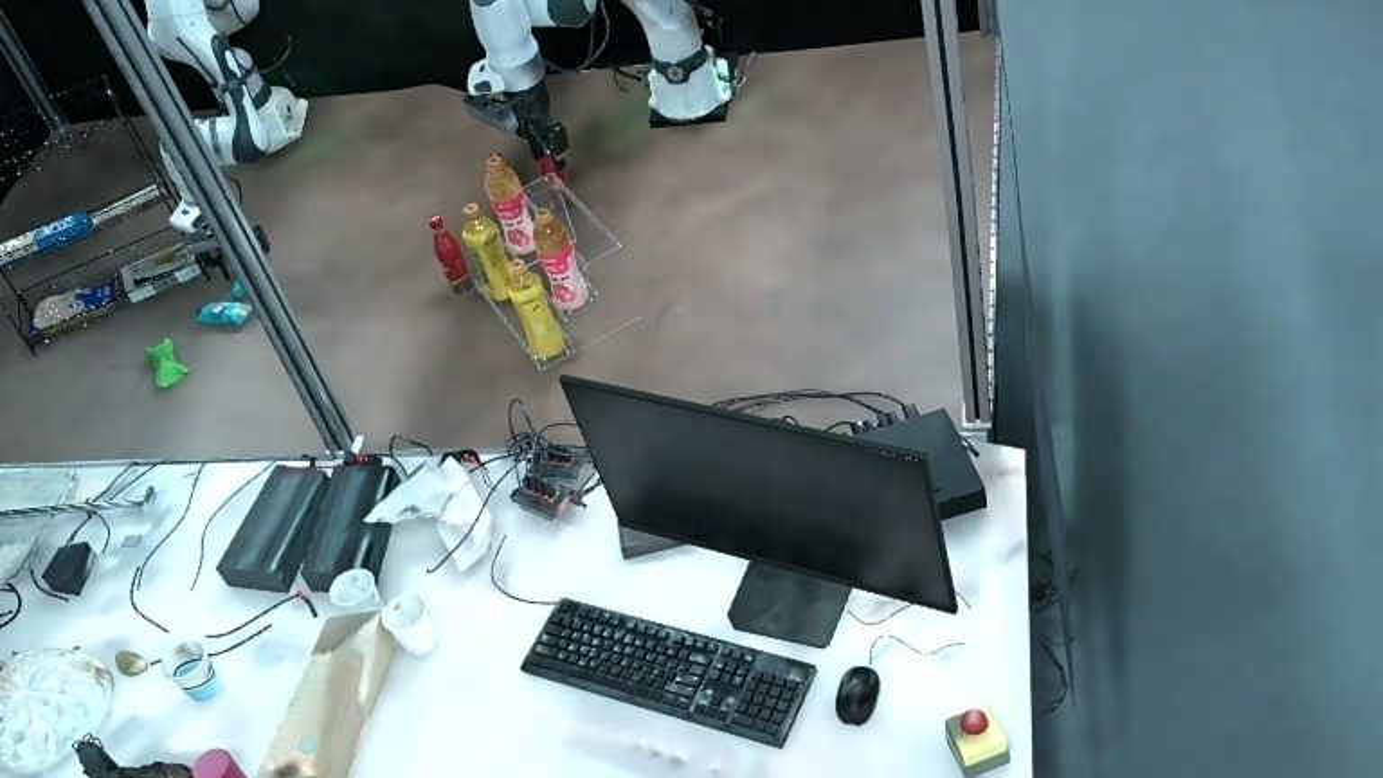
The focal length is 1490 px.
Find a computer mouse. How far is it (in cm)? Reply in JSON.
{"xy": [861, 708], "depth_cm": 212.4}
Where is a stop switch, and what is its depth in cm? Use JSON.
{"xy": [969, 751], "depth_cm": 200.3}
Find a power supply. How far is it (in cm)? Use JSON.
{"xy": [350, 499], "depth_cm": 259.5}
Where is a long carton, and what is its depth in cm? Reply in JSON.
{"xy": [310, 721], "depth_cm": 224.1}
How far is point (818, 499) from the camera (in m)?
2.018
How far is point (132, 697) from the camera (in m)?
2.458
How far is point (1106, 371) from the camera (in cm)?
347.5
